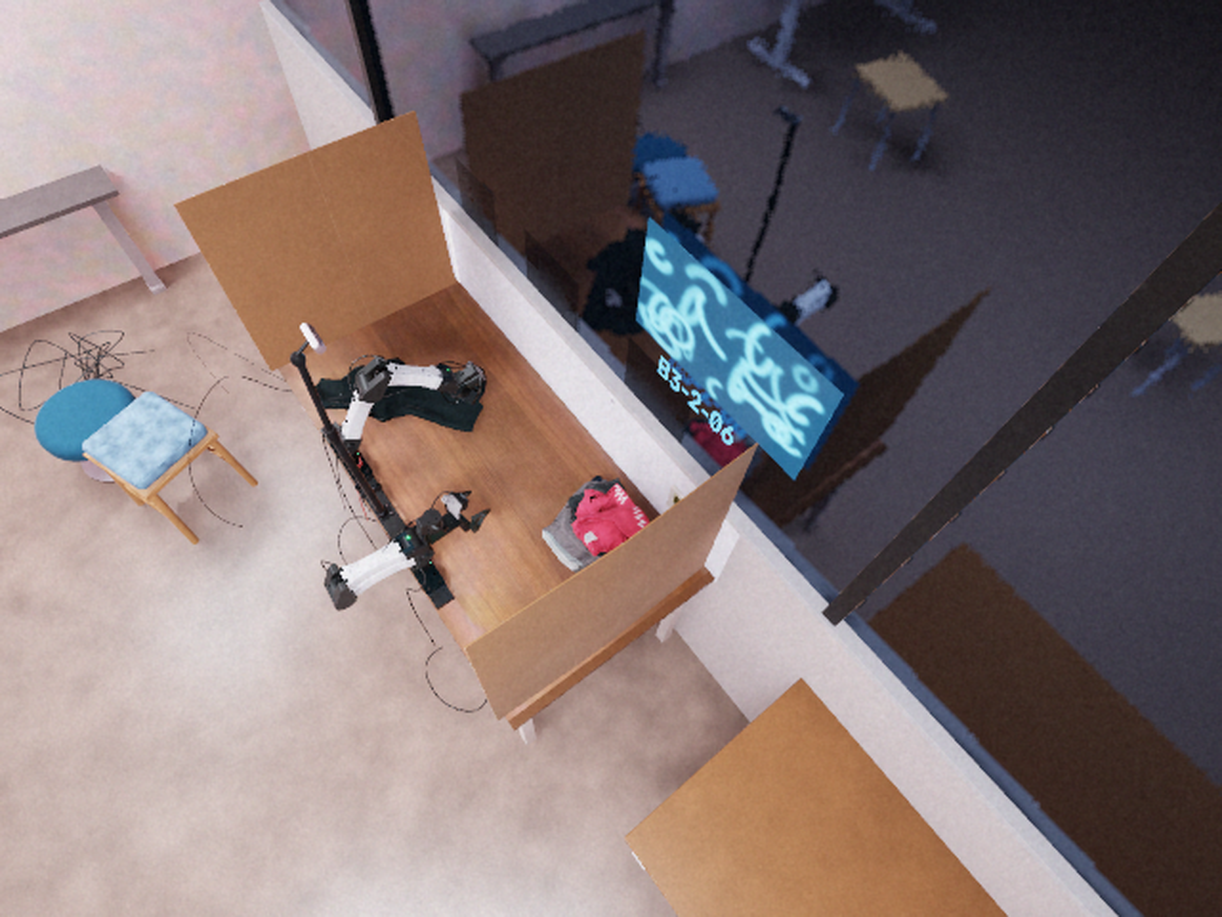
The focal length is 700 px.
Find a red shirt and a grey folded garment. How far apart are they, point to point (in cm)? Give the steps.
Red shirt: at (600, 530), depth ≈ 231.2 cm
Grey folded garment: at (568, 551), depth ≈ 232.6 cm
Gap across the image ≈ 12.9 cm
Depth gap = 232.6 - 231.2 = 1.4 cm
Distance = sqrt(gap across the image^2 + depth gap^2) = sqrt(12.9^2 + 1.4^2) = 13.0 cm
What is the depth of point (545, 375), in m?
2.698
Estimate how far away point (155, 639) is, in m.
2.869
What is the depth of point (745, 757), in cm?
207.0
